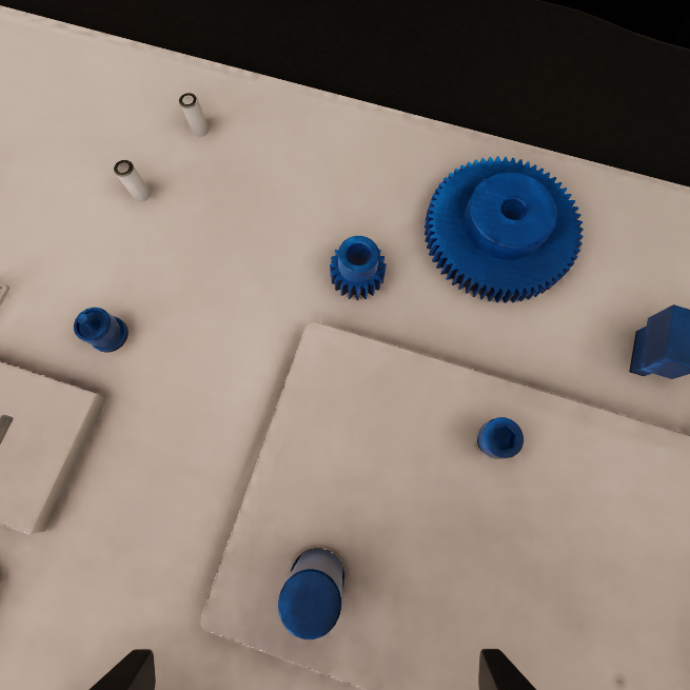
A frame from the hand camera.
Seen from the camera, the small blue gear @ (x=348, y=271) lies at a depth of 18 cm.
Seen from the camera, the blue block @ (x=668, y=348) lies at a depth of 17 cm.
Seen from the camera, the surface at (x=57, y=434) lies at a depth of 18 cm.
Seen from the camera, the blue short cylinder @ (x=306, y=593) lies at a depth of 13 cm.
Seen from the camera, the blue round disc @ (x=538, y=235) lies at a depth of 18 cm.
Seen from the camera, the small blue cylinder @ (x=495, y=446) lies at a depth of 16 cm.
